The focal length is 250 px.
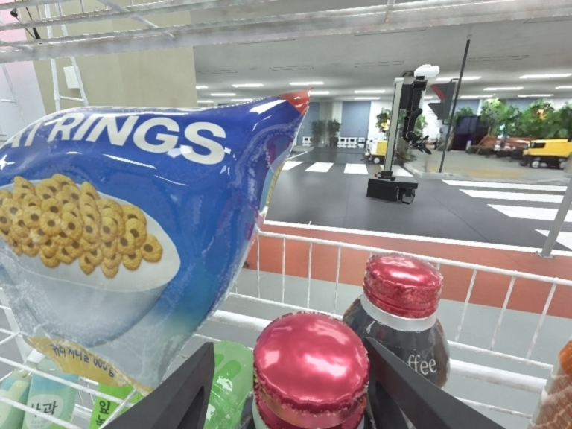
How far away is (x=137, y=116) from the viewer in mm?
163

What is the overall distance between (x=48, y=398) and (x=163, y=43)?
477 millimetres

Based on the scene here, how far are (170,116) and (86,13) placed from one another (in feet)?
0.531

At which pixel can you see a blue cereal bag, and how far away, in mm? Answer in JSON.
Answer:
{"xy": [89, 214], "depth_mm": 174}

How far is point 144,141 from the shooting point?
15.3 centimetres

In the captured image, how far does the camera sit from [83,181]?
0.530ft

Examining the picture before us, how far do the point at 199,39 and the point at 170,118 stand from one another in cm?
8.9

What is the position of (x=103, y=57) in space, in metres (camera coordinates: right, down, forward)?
(-1.064, -0.916, 1.466)

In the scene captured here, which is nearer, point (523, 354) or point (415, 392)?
point (415, 392)

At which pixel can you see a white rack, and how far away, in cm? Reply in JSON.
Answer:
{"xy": [56, 89], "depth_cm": 127.3}

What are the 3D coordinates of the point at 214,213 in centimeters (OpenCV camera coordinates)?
(-4.2, -0.1, 14.7)

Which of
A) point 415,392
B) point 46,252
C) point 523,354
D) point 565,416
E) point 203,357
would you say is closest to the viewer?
point 415,392

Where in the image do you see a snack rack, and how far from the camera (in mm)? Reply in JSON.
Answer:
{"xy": [425, 15], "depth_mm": 156}

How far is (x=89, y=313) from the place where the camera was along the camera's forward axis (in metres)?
0.180

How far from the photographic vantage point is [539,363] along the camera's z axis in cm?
20.3

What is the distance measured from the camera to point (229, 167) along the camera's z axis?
0.144m

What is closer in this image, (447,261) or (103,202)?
(103,202)

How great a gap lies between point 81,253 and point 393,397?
0.213 meters

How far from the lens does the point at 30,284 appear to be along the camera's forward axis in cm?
19.6

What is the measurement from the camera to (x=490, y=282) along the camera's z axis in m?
1.514
